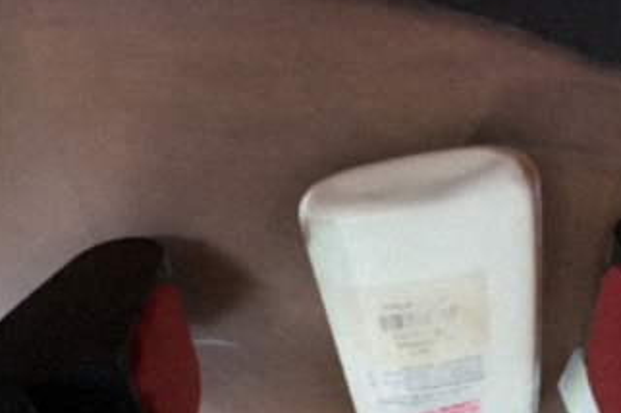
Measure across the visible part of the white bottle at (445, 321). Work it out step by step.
True size ≈ 4.7 cm
Endpoints: (335, 344), (541, 302)
Size in pixels = √((541 − 335)² + (344 − 302)²) = 210 px
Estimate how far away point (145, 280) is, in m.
0.10
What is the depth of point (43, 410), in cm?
7.1
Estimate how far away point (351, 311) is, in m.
0.10
